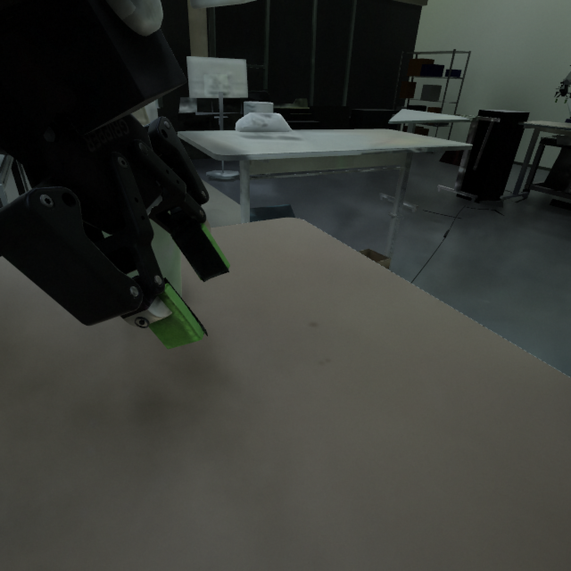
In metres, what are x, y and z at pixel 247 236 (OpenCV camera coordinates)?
(-0.062, -0.080, 0.609)

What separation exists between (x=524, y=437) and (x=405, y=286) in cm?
23.2

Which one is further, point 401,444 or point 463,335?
point 463,335

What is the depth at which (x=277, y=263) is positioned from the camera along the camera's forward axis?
52.5 centimetres

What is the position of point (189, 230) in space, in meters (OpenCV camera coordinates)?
(-0.062, -0.036, 0.241)

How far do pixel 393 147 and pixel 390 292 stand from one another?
1.205 metres

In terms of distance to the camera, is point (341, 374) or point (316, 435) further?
point (341, 374)

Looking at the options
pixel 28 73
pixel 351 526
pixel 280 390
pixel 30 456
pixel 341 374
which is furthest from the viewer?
pixel 341 374

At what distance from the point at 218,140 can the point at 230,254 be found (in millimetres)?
1057

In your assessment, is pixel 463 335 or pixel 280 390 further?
pixel 463 335

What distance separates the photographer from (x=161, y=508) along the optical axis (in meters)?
0.222

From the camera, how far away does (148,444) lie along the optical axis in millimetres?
260

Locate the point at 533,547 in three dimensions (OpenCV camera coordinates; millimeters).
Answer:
(142, 149, 212)

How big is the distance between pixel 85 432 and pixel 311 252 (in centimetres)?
38.4

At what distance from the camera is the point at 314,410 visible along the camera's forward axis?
0.962ft

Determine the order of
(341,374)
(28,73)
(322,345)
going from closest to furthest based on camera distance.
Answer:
(28,73)
(341,374)
(322,345)

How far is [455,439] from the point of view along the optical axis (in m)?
0.275

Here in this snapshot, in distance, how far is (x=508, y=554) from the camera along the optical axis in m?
0.208

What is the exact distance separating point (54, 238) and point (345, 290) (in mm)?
369

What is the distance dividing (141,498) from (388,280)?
0.375m

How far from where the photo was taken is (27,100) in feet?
0.459

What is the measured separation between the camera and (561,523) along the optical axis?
0.225 meters

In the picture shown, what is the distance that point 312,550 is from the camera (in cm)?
20.6
